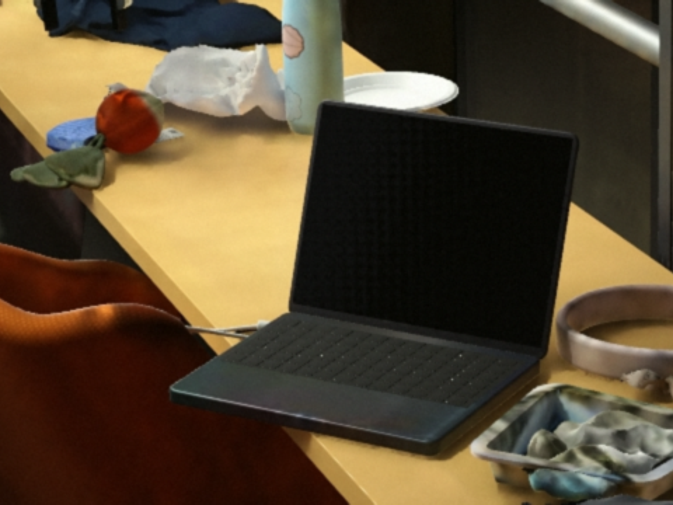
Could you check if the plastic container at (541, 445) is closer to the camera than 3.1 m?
yes
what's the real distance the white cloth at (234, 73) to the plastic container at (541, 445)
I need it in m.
1.09 m
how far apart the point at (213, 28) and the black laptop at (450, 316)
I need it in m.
1.10 m
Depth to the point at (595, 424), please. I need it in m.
2.25 m
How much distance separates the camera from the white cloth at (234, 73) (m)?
3.20 m
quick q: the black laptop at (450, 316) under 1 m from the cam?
no
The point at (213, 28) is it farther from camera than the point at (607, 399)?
yes
